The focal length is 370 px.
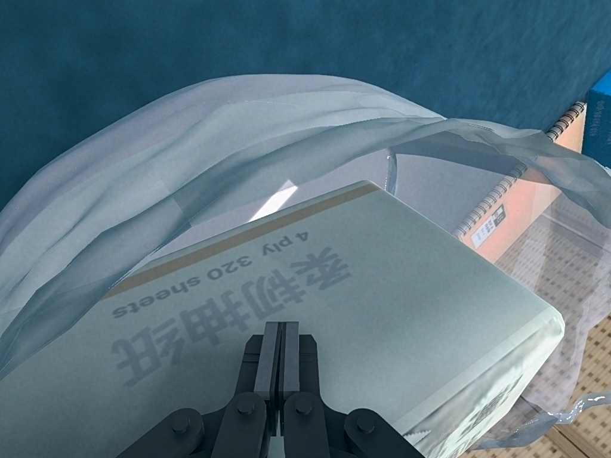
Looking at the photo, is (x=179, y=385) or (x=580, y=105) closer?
(x=179, y=385)

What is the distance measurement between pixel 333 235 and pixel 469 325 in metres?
0.094

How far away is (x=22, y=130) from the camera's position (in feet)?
0.518

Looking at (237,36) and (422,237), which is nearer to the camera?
(237,36)

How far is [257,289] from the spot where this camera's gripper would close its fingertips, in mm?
57

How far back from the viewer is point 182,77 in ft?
0.596

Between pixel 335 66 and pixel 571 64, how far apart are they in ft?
1.003

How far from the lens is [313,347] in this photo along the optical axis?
0.143m

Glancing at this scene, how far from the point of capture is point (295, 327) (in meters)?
0.147

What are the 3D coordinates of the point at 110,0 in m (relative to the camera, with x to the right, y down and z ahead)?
(-0.079, -0.093, 0.151)

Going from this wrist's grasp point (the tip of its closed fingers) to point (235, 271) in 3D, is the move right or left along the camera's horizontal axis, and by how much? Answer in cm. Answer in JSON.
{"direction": "left", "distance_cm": 3.1}

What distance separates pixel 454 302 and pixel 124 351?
0.167m

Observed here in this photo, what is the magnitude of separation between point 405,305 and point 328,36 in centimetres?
15.7

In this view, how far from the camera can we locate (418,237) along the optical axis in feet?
0.777

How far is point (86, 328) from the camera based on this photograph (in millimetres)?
184

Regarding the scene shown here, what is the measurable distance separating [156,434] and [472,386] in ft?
0.423

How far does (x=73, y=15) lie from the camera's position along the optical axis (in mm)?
147

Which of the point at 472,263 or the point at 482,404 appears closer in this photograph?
the point at 482,404

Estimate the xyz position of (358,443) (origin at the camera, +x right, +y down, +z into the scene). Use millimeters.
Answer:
(15, 59, 102)

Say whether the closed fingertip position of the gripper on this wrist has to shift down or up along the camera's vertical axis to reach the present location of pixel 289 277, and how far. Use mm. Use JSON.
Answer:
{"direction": "up", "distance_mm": 22}

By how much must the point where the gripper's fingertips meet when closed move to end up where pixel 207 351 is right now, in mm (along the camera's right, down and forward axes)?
(-37, 8, 22)

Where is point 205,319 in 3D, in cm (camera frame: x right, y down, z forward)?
(-5.1, 4.6, 18.7)

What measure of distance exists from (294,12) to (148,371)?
191 mm

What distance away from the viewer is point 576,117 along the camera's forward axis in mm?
427

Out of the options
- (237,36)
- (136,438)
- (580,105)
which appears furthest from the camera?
(580,105)

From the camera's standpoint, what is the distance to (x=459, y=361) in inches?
6.66

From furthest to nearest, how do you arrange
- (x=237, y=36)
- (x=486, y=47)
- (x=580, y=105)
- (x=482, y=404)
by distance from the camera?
(x=580, y=105)
(x=486, y=47)
(x=237, y=36)
(x=482, y=404)
